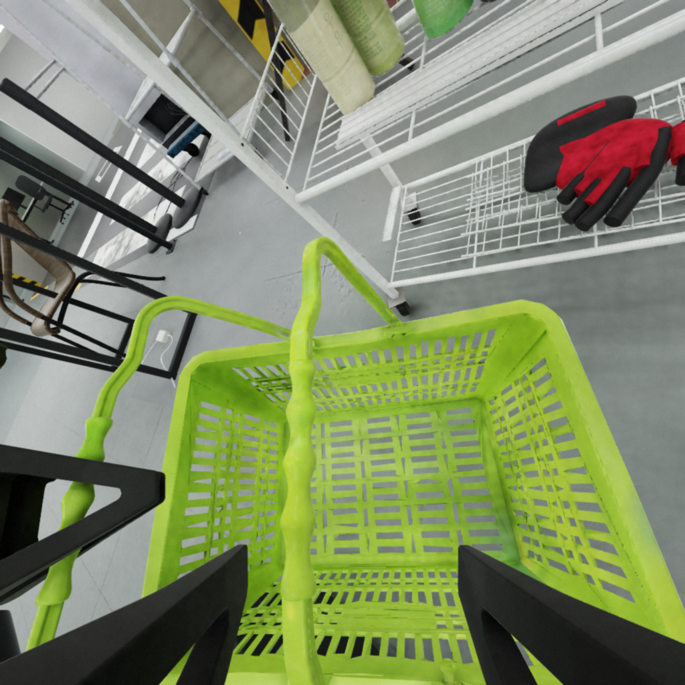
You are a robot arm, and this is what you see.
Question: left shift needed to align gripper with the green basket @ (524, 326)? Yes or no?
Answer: No

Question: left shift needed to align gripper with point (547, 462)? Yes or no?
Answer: No

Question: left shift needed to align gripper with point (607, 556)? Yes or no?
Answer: No

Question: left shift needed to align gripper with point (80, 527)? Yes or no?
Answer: Yes

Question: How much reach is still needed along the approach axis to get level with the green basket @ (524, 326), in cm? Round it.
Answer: 19 centimetres more.

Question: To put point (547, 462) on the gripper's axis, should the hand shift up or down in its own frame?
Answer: Move the gripper down.

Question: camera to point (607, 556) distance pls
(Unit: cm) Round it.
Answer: It's about 21 centimetres away.

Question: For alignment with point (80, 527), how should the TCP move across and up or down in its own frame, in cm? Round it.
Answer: It's 12 centimetres left and 2 centimetres down.

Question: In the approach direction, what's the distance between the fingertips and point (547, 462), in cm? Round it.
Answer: Around 18 centimetres to go.

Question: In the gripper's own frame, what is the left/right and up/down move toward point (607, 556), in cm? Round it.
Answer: Move 18 centimetres right and 8 centimetres down.

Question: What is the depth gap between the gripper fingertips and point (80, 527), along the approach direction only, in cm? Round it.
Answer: I'd say 5 centimetres.

